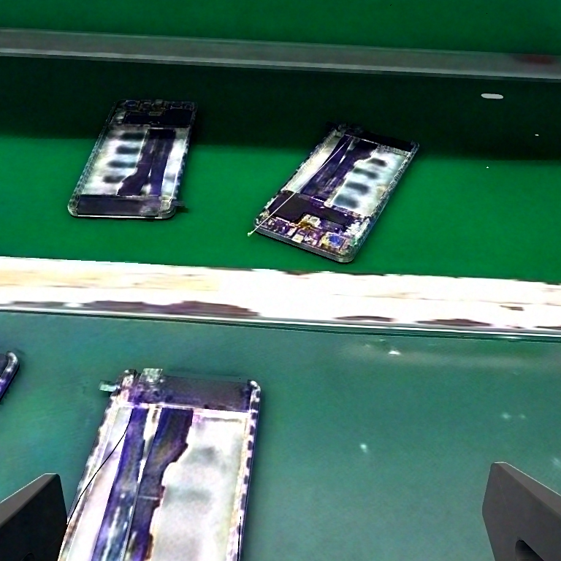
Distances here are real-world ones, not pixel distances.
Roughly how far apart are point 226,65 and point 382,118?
0.18 metres

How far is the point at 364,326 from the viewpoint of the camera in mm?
308

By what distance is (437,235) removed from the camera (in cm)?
37.3

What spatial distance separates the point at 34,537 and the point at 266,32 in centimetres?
61.5

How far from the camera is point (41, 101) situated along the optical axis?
19.19 inches

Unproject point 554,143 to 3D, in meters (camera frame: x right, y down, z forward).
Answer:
(0.242, -0.121, 0.465)

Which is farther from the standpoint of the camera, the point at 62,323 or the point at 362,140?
the point at 362,140

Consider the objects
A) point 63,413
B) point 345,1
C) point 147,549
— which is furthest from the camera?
point 345,1

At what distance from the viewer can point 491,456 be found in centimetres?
25.7

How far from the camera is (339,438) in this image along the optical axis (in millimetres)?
261

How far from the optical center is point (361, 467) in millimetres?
251

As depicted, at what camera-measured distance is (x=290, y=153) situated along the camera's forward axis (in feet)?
1.45

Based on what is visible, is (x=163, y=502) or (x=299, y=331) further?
(x=299, y=331)

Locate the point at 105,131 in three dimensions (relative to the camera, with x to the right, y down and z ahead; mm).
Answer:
(-147, -125, 442)

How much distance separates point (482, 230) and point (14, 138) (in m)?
0.39

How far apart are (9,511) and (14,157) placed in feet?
1.31

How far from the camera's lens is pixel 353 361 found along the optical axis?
11.56 inches
